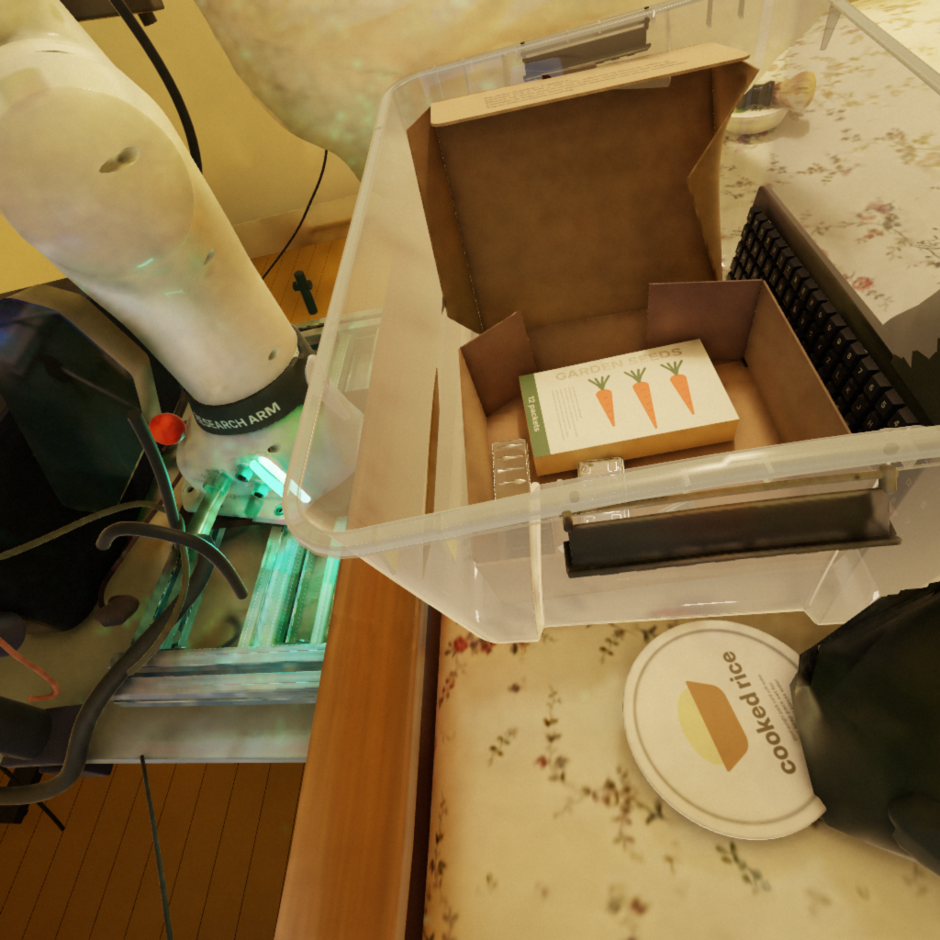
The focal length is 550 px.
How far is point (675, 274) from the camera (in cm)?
61.2
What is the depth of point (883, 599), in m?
0.349
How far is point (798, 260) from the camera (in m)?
0.518
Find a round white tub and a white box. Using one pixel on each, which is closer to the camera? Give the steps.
Round white tub: pixel (748, 780), depth ≈ 33.8 cm
White box: pixel (687, 416), depth ≈ 51.2 cm
Comparison: 33.8 < 51.2
Closer to the camera: round white tub
